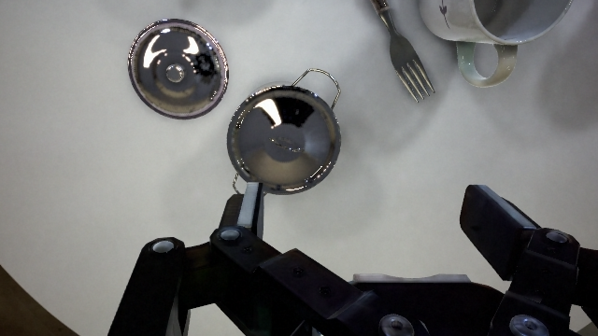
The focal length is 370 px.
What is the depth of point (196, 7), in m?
0.342
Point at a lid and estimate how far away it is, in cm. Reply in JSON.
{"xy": [280, 142], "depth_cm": 32.3}
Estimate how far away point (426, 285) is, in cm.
9.5
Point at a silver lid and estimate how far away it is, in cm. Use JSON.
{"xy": [158, 73], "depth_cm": 34.8}
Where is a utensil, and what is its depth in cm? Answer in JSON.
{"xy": [405, 56], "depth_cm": 37.1}
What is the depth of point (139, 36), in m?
0.346
